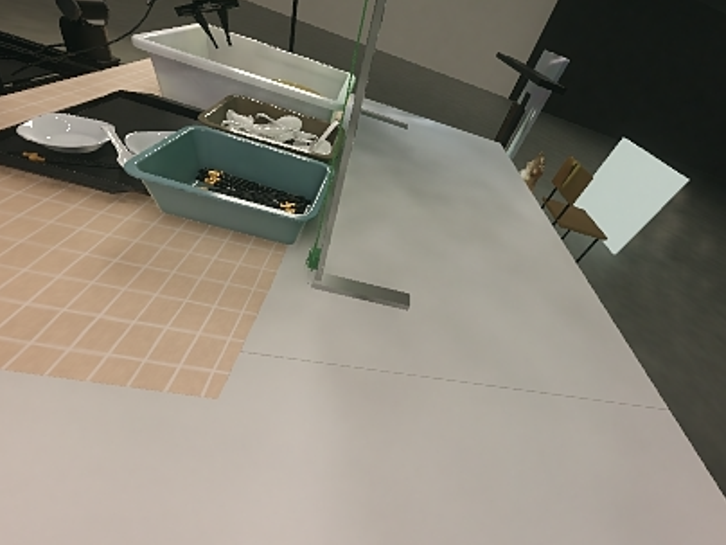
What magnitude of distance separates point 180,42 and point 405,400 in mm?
1124

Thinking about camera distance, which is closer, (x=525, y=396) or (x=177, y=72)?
(x=525, y=396)

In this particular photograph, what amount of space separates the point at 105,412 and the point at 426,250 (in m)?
0.571

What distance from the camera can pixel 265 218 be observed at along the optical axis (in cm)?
55.5

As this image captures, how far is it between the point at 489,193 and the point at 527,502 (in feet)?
2.909

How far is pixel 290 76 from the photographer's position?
111.7cm

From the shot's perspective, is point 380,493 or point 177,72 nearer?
point 380,493

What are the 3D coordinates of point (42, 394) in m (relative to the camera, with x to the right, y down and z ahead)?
(-0.323, 0.123, 0.369)

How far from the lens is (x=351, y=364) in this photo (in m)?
0.466

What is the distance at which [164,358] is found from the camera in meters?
0.418

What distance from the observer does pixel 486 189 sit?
1.046 meters

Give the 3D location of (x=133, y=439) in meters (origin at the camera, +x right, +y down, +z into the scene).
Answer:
(-0.226, 0.167, 0.356)

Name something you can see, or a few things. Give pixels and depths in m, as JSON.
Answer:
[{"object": "blue box", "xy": [220, 151], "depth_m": 0.684}, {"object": "black tray", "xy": [78, 175], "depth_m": 0.581}, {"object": "white bowl", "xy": [69, 137], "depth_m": 0.675}]

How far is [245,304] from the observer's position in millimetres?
498

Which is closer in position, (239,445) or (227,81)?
(239,445)

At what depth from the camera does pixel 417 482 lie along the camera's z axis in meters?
0.377

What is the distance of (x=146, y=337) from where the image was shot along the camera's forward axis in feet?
1.419

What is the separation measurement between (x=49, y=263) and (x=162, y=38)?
71.8 centimetres
